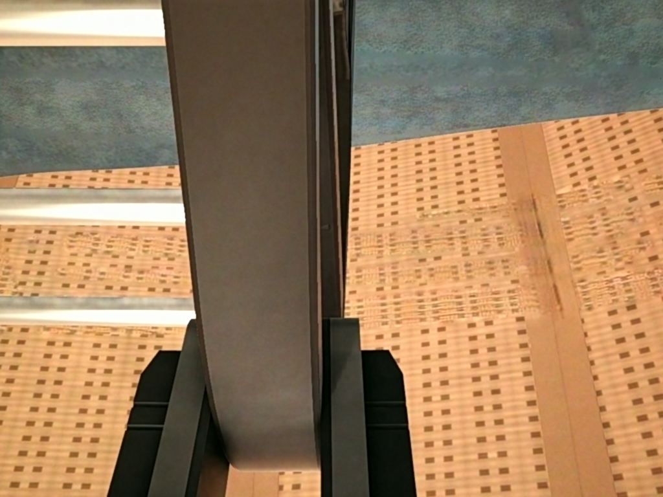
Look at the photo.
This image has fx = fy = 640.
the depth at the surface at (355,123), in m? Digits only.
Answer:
0.656
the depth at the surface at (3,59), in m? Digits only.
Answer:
0.590
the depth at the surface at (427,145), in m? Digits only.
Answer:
1.043
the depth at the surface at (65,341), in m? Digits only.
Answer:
0.885
